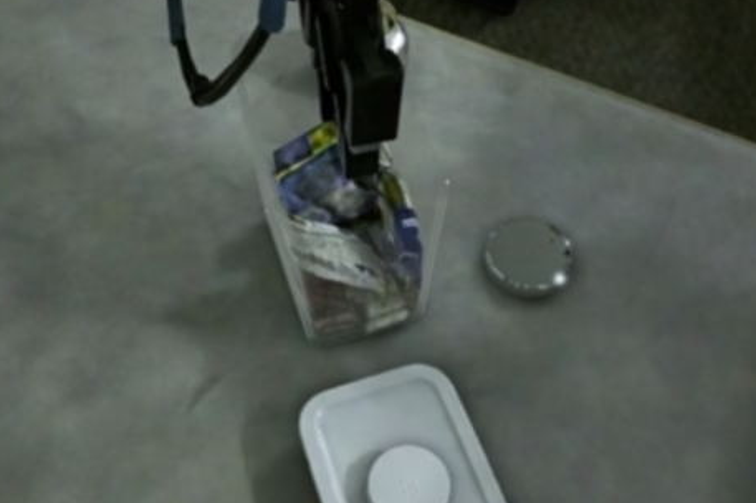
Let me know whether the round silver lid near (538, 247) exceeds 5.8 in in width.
no
